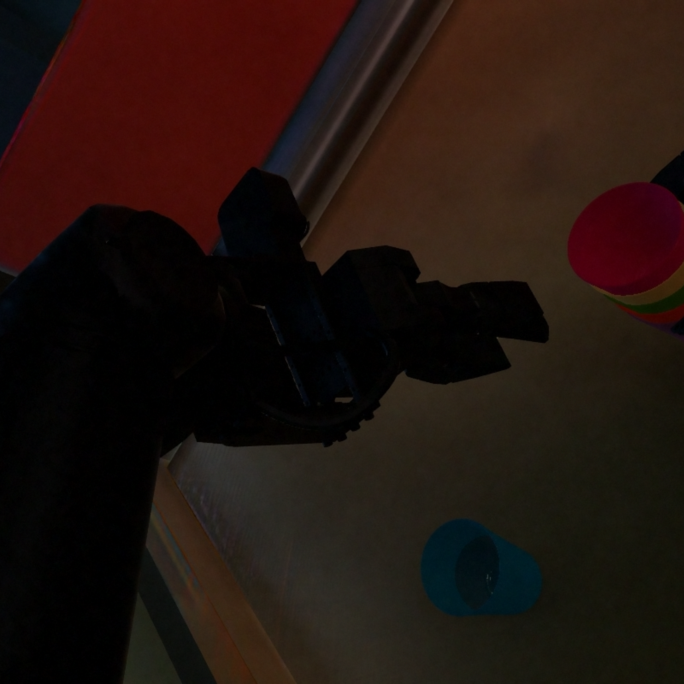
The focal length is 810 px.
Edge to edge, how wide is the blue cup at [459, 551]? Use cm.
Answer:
Around 9.9 cm, I'd say.
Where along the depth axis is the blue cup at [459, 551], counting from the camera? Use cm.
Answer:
Estimated at 71.0 cm.
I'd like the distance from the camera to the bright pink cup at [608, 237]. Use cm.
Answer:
I'd say 59.3 cm.
